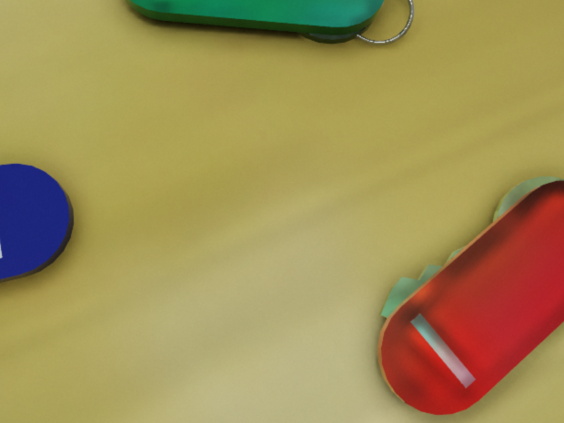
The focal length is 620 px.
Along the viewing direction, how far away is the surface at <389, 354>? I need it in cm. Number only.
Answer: 11.7
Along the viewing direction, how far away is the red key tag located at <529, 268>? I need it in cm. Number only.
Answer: 12.1
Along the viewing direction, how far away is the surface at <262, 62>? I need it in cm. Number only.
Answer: 13.6
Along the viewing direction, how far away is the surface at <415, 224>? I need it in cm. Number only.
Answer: 12.9
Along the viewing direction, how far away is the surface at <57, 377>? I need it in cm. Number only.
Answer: 12.0
